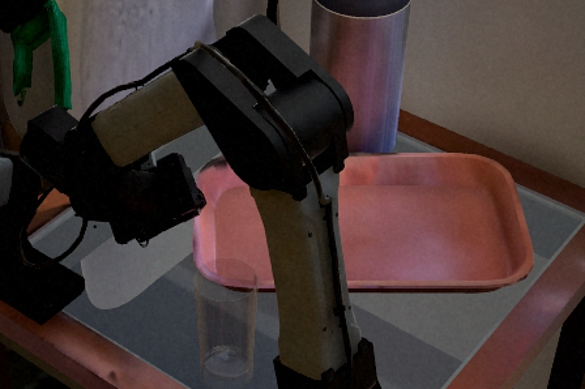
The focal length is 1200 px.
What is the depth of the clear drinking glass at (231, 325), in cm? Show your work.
Physical size ≈ 5.7 cm
Edges: (197, 325), (254, 325)
Size in the image = 254 - 197 = 57 px
Depth = focal length × physical size / size in the image = 1200 × 5.7 / 57 = 120.0 cm
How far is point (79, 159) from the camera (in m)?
1.11
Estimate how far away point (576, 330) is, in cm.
157.3
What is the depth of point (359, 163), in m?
1.49
